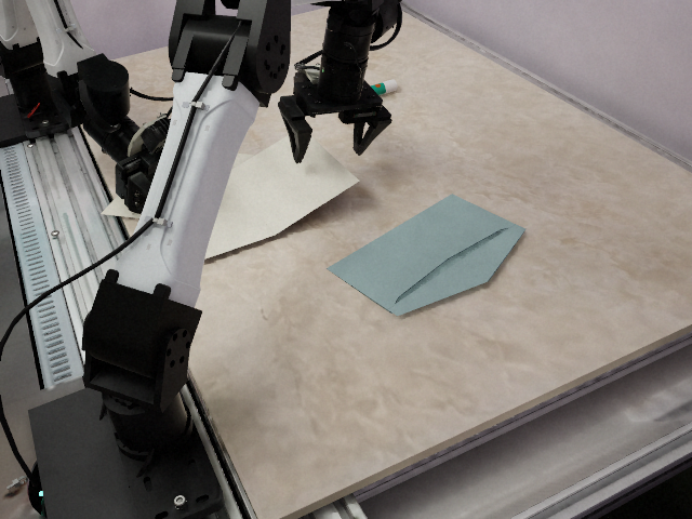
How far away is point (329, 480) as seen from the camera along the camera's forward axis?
626 millimetres

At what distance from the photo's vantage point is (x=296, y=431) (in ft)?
2.197

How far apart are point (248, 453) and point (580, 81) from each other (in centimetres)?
84.1

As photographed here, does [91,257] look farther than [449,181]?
No

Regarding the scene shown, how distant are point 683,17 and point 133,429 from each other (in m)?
0.851

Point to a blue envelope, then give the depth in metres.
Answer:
[411,280], 0.822 metres

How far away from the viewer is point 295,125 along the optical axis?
0.897 metres

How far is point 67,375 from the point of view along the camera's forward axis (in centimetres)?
75.0

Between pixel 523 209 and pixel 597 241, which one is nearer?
pixel 597 241

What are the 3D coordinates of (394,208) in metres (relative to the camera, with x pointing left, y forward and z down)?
(-0.064, 0.944, -0.068)

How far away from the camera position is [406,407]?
0.683 m

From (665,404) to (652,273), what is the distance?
0.156m

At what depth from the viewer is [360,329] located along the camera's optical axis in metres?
0.770

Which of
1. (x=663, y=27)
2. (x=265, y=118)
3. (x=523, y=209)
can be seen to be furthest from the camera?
(x=265, y=118)

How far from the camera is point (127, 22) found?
1449 millimetres

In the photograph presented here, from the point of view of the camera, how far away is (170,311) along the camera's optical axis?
22.90 inches

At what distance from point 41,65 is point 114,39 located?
0.295 meters

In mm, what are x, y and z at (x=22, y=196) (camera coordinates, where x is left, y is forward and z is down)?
(469, 1036, -92)
